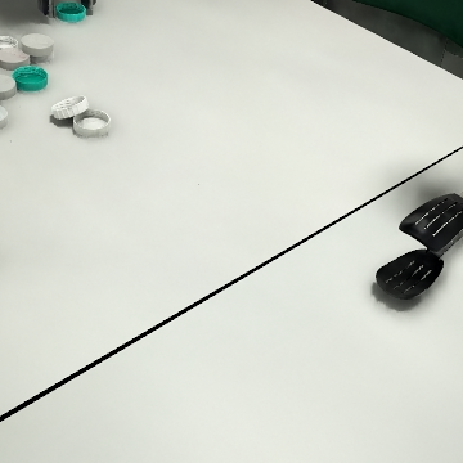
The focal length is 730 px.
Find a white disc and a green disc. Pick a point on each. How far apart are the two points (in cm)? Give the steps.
White disc: pixel (94, 120), depth: about 82.5 cm
Green disc: pixel (76, 13), depth: about 102.0 cm
Gap in the image plane: about 19.0 cm
Depth gap = 102.0 - 82.5 = 19.5 cm
Distance = sqrt(gap in the image plane^2 + depth gap^2) = sqrt(19.0^2 + 19.5^2) = 27.2 cm
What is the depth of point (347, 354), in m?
0.611
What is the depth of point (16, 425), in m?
0.523
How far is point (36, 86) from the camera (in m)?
0.853
